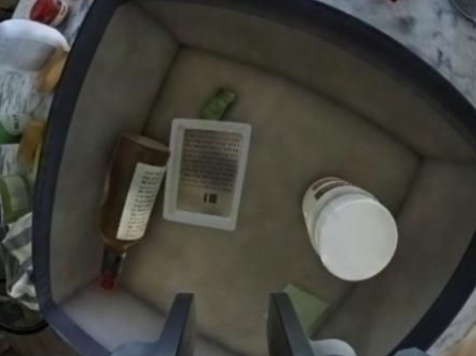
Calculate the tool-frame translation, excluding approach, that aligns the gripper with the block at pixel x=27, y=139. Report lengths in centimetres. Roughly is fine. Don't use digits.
twenty-nine centimetres to the left, eleven centimetres up
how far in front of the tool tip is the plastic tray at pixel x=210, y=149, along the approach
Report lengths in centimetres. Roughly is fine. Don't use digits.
fourteen centimetres
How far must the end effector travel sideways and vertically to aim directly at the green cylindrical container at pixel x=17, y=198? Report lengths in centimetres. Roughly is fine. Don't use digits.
thirty-three centimetres to the left, two centimetres up
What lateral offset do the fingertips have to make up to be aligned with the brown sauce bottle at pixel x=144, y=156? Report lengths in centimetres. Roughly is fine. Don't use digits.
seven centimetres to the left
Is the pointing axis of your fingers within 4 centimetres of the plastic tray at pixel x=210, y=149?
no
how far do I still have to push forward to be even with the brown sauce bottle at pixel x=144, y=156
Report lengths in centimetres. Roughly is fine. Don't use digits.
eleven centimetres
